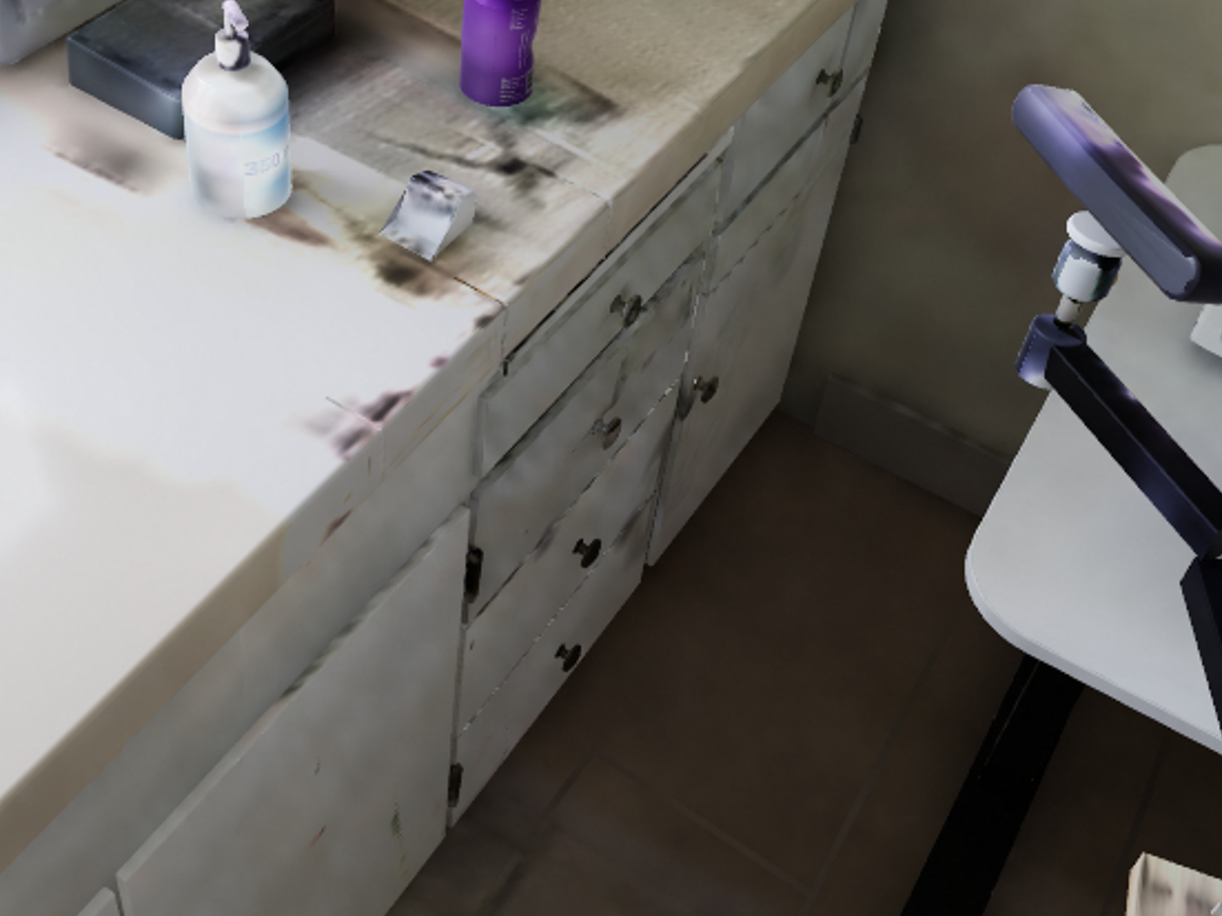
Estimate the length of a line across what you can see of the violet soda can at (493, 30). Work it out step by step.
True size: about 6.3 cm
Endpoints: (461, 29), (536, 33)
Size in pixels = sqrt((536 - 461)^2 + (33 - 29)^2) = 75 px
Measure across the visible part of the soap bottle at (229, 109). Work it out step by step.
True size: about 7.6 cm
Endpoints: (184, 112), (288, 106)
Size in pixels = sqrt((288 - 184)^2 + (112 - 106)^2) = 104 px
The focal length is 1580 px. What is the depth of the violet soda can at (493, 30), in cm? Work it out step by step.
Distance from the camera = focal length * true size / size in pixels = 1580 * 6.3 / 75 = 132.7 cm
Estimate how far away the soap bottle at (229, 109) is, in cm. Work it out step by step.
Distance from the camera = focal length * true size / size in pixels = 1580 * 7.6 / 104 = 115.5 cm
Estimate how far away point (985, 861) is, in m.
1.929
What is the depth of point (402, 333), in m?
1.165
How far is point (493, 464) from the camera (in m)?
1.415
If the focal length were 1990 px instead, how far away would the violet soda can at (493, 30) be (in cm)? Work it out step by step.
Distance from the camera = focal length * true size / size in pixels = 1990 * 6.3 / 75 = 167.2 cm
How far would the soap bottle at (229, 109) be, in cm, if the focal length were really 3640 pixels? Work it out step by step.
Distance from the camera = focal length * true size / size in pixels = 3640 * 7.6 / 104 = 266.0 cm
